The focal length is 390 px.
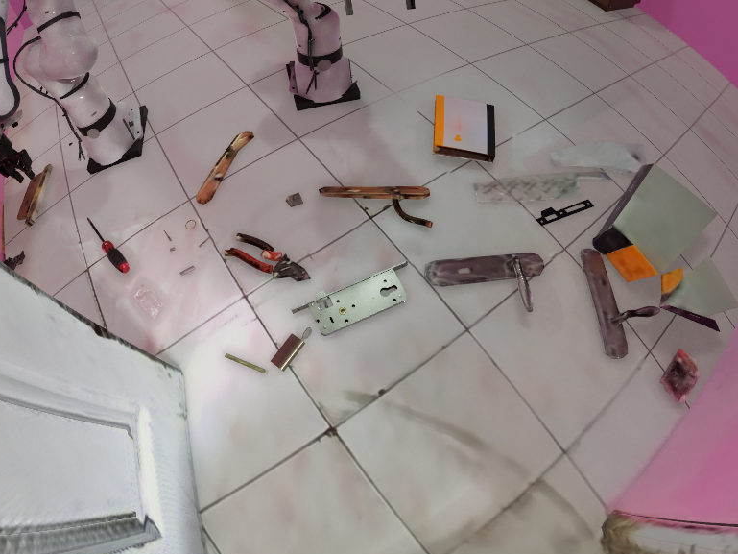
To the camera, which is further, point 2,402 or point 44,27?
point 44,27

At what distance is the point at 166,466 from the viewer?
0.50m

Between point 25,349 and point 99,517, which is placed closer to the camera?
point 25,349

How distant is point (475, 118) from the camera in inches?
35.68

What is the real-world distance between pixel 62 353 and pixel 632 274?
99.2 centimetres

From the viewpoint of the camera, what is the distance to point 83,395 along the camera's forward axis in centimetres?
35.5

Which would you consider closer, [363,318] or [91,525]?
[91,525]

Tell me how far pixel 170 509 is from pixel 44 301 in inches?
14.27

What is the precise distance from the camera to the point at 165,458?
506 mm

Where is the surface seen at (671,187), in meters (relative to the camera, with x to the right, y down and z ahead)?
(0.774, -0.230, 0.780)

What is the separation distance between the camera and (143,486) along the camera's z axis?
1.392 feet

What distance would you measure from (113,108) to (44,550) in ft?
3.21

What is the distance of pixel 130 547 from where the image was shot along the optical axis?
0.33 metres

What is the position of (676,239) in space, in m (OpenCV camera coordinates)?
(0.711, -0.089, 0.714)

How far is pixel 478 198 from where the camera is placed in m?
0.83

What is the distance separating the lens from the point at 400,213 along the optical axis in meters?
0.80

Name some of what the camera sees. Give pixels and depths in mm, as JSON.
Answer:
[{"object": "long clear plastic sleeve", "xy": [566, 180], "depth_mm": 860}, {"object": "long mottled brown bar", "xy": [37, 182], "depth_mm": 862}, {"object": "clear plastic wrap", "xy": [613, 152], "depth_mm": 914}]

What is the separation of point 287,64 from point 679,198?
113.1cm
